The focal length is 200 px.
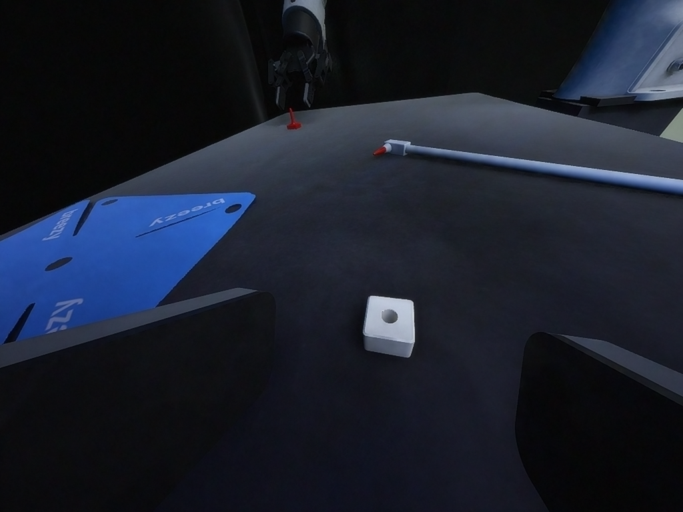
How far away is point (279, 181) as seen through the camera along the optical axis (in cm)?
21.6

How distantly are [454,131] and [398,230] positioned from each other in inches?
10.59

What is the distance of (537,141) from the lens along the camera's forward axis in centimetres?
22.6

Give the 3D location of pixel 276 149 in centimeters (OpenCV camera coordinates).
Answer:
(-10.3, -16.8, 32.1)

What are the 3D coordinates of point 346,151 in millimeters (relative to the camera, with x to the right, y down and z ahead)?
(7, -142, 275)

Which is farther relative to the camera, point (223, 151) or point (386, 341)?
point (223, 151)

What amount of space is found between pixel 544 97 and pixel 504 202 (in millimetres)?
532

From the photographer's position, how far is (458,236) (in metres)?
0.118

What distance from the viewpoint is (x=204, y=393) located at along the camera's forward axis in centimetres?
2.9

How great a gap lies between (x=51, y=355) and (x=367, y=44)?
1.528 m

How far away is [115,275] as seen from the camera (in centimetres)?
12.2

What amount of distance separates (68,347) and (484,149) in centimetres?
30.2

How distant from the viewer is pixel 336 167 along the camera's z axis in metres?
0.229

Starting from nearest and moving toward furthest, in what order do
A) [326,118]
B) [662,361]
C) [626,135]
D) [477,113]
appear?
1. [662,361]
2. [626,135]
3. [477,113]
4. [326,118]

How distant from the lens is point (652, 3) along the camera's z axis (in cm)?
28.2

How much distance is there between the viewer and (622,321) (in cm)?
7.4

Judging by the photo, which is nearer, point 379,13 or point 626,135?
point 626,135
